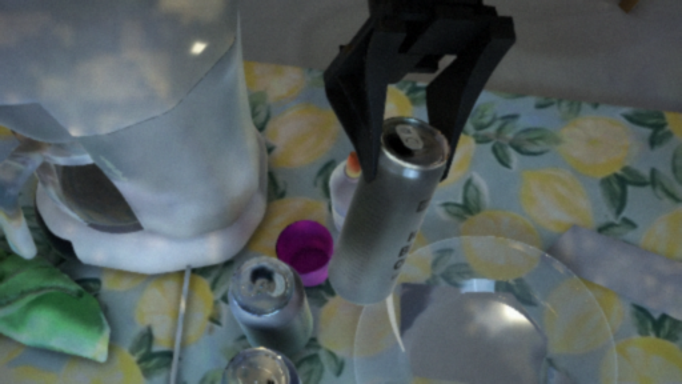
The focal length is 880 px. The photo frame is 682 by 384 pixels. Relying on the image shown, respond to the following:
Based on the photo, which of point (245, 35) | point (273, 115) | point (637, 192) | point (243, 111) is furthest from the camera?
point (245, 35)

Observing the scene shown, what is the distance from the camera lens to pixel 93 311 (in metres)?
0.849

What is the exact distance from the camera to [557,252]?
0.857m

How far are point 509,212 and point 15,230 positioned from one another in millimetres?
465

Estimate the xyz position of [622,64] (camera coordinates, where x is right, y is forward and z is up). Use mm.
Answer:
(584, 1822, 264)

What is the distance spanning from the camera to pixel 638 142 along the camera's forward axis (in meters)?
0.906

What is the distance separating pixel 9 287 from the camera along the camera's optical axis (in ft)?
2.808

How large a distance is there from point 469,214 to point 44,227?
419 millimetres

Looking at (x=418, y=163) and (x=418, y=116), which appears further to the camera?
(x=418, y=116)

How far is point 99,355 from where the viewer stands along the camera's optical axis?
829 mm

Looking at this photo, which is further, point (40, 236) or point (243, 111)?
point (40, 236)

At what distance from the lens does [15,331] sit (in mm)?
848

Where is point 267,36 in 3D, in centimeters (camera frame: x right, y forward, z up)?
(-16.0, 190.6, 33.6)

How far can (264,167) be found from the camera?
892mm

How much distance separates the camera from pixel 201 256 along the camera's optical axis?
849 mm

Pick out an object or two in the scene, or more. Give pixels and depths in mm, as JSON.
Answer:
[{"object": "silver can", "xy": [418, 156], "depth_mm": 618}]

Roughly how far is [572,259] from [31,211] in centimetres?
55.1

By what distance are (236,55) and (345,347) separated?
315 mm
